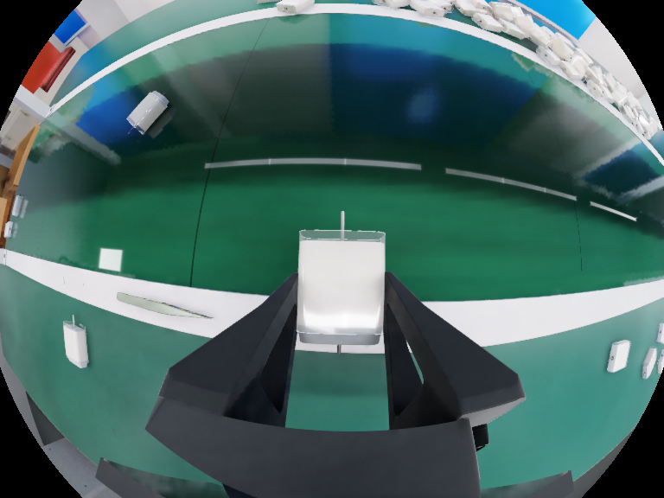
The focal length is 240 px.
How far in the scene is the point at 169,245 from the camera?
191 millimetres

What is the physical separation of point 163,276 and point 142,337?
0.225 feet

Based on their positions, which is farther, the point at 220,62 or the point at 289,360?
the point at 220,62

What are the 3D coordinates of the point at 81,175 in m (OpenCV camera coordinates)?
(-0.381, -0.112, 0.215)

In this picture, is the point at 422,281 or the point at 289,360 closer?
the point at 289,360

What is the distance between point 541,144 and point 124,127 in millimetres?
548

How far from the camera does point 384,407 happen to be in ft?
0.530

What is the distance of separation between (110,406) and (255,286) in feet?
0.875

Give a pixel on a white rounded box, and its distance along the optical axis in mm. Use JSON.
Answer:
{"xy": [352, 290], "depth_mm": 105}

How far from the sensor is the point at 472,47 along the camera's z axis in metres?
0.227

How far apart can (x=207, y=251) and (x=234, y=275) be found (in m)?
0.034

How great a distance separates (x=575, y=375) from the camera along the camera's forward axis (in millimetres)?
151

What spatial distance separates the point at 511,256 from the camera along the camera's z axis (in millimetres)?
180

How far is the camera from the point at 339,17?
0.239 m

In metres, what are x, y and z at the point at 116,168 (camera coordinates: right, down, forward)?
(-0.275, -0.103, 0.210)

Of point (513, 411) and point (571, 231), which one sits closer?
point (513, 411)

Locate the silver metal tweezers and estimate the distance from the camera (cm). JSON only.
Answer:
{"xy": [137, 302], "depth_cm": 17.2}

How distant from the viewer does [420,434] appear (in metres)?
0.035

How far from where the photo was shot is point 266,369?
0.091 metres
